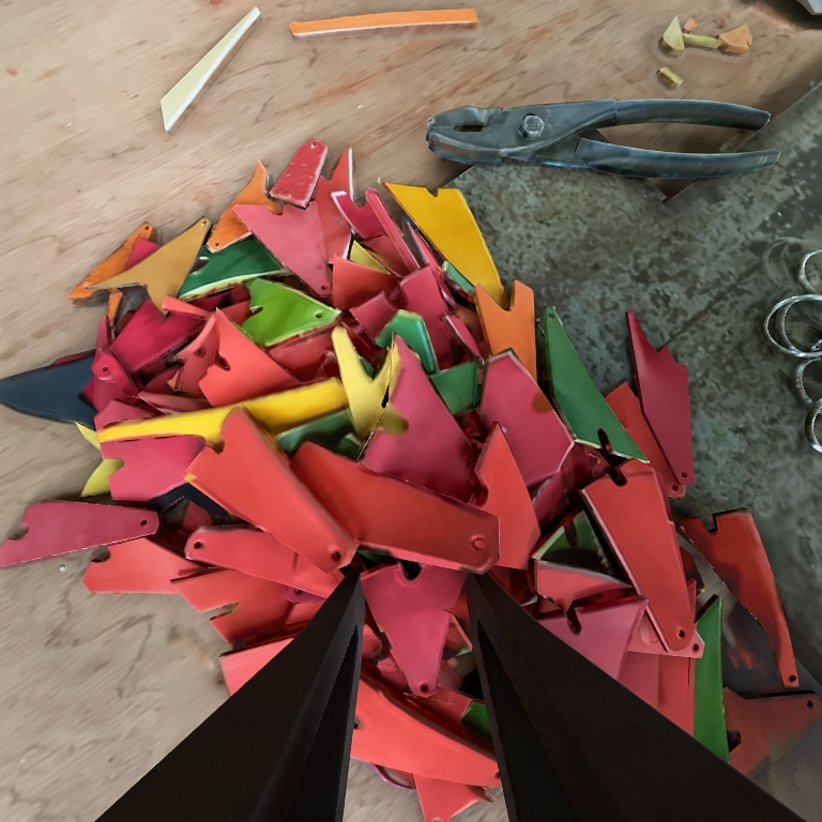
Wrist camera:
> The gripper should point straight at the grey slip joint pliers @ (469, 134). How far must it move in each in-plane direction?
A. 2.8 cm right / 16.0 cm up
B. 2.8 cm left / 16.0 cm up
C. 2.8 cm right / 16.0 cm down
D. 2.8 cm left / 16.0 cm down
A. 2.8 cm right / 16.0 cm up
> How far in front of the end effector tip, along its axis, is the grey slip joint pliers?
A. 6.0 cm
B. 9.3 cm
B. 9.3 cm
